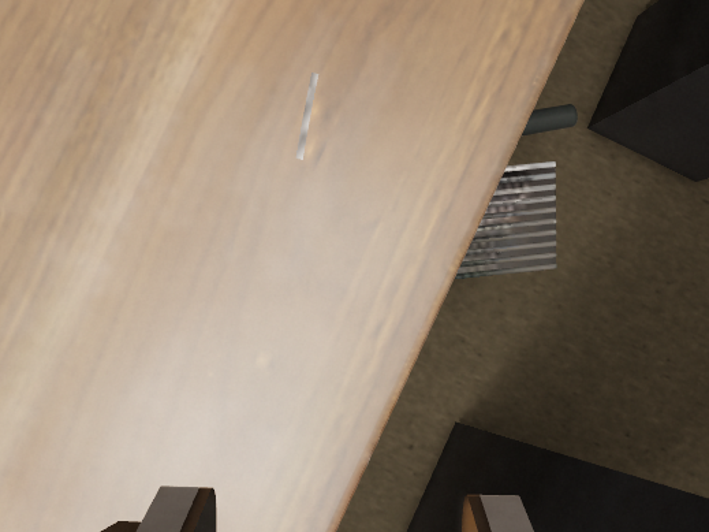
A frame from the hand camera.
> So which is further, pixel 138,384 or pixel 476,334?
pixel 476,334
> Pixel 689,18 is it farther from camera than pixel 291,346?
yes
> From the viewpoint of this shot, is pixel 63,328 under 0.2 m away?
no
